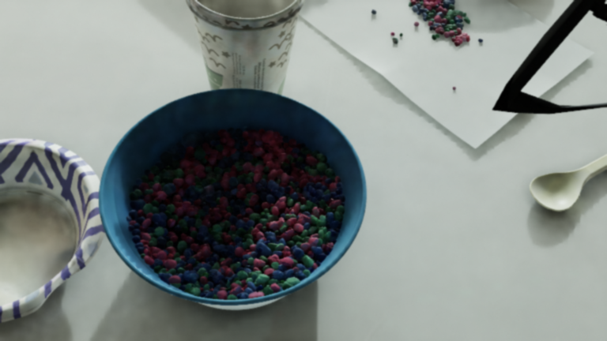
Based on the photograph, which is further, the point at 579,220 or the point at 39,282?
the point at 579,220

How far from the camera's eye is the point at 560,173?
1.788 ft

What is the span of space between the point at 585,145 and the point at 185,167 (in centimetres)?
33.7

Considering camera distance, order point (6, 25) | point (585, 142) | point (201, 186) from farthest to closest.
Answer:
point (6, 25) > point (585, 142) > point (201, 186)

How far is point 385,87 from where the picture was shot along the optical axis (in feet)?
1.986

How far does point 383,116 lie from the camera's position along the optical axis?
583 millimetres

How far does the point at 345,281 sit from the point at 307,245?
0.055 m

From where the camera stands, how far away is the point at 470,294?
483mm

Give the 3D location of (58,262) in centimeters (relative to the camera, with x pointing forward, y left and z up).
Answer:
(47.9, 17.4, -6.5)

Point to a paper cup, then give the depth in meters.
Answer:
(262,65), 0.510 meters

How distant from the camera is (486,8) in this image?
678 millimetres

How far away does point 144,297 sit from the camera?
0.467 meters

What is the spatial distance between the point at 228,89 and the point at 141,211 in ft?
0.363

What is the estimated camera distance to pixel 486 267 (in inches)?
19.57

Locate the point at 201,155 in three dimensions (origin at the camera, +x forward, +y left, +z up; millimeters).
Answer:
(498, 75, 11)

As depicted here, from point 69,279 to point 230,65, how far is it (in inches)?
7.59

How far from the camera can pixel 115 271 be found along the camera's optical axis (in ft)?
1.570

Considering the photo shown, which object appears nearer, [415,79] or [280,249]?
[280,249]
